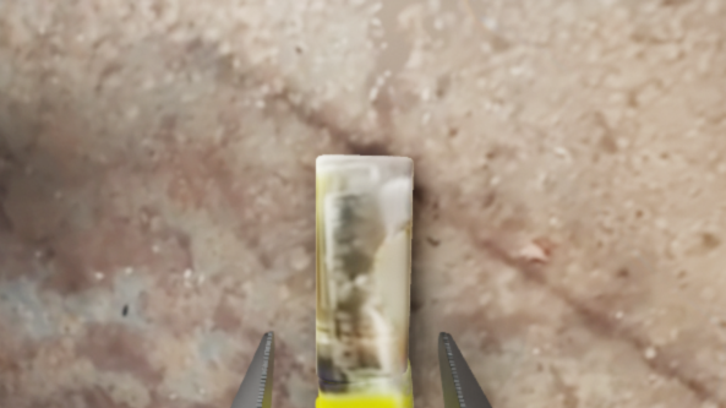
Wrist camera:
1. I need to center on the spot at pixel [305, 39]. Shift left or right?
left
2. Does the spot at pixel [599, 268] appear on the left or right relative to the tool tip?
right
3. Are my finger tips less than 0.06m off from the lighter at [361, 234]?
Yes
4. need to line the fingers up with the spot at pixel [203, 129], which way, left or right?
left
